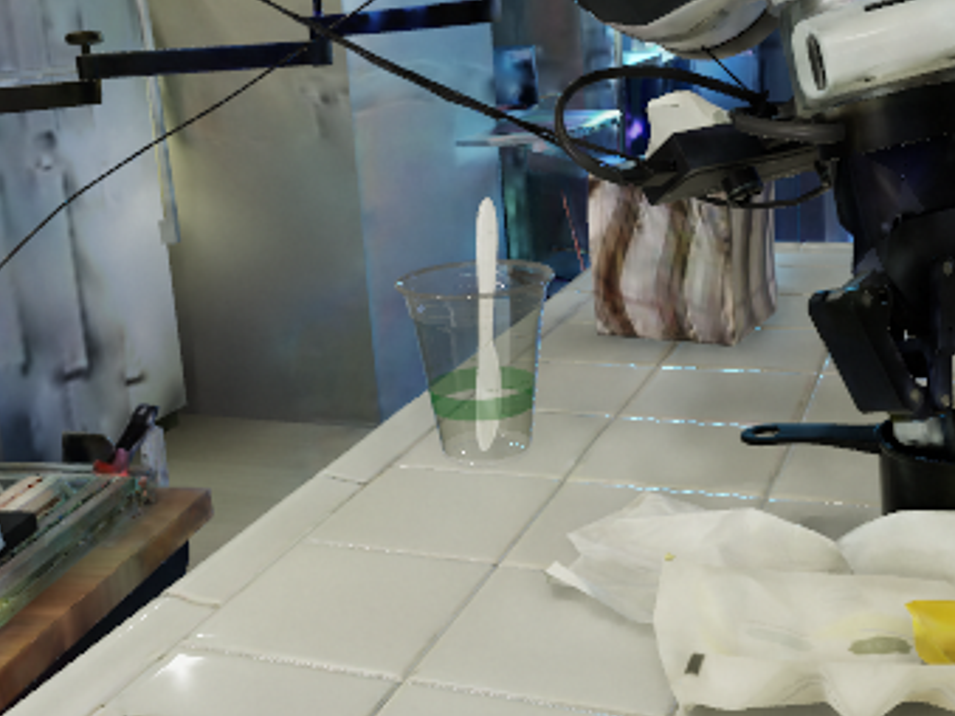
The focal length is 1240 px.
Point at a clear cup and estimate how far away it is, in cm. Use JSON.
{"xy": [454, 345], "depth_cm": 71.1}
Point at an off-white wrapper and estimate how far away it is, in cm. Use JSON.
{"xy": [756, 615], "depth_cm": 52.1}
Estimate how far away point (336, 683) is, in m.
0.515
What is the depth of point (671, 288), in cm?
95.6
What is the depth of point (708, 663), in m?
0.439
